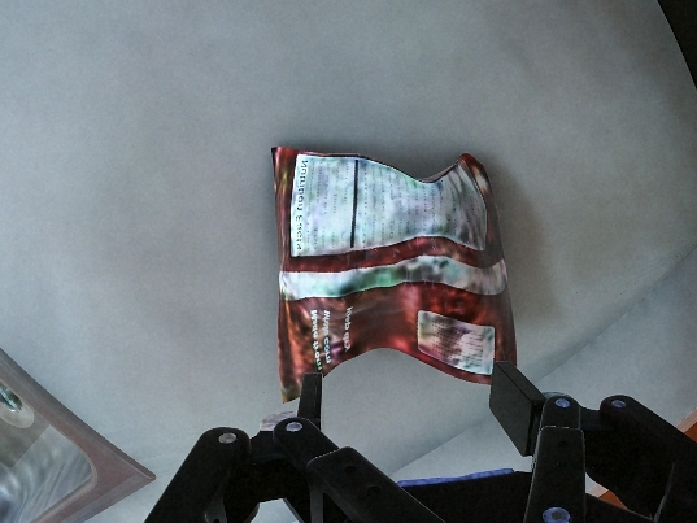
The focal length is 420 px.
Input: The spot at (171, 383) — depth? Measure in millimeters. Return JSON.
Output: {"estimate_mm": 266}
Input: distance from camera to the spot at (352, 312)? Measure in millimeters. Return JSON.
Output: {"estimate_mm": 185}
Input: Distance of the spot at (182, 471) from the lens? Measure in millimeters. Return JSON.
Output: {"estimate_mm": 86}
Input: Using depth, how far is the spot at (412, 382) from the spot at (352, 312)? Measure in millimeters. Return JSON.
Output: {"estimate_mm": 118}
